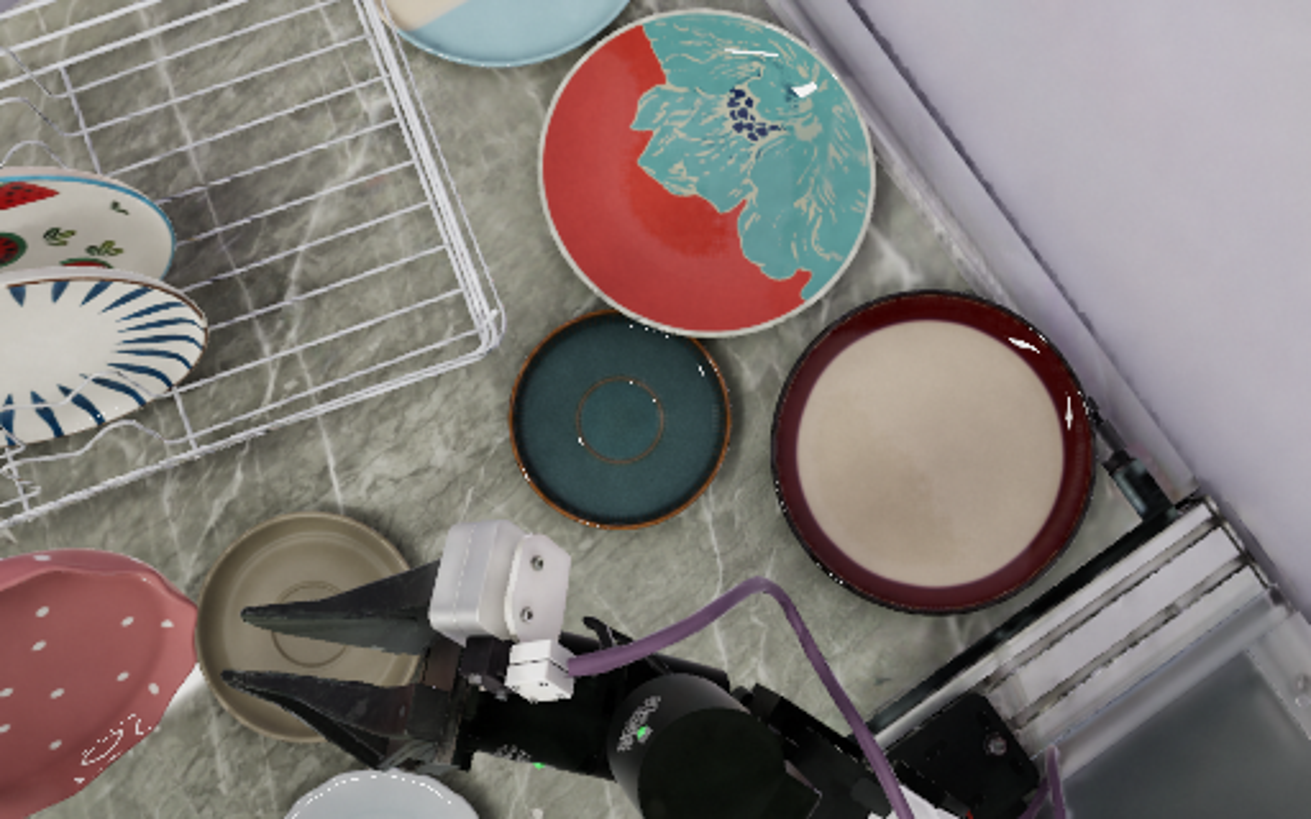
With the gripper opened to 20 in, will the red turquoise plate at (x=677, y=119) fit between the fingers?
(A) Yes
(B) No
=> A
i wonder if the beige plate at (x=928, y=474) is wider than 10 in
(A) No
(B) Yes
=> A
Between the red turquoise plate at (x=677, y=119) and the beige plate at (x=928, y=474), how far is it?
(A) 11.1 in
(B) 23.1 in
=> A
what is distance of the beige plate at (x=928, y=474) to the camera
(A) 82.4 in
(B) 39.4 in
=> B
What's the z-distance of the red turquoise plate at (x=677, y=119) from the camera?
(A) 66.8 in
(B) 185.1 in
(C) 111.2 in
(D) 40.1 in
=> D
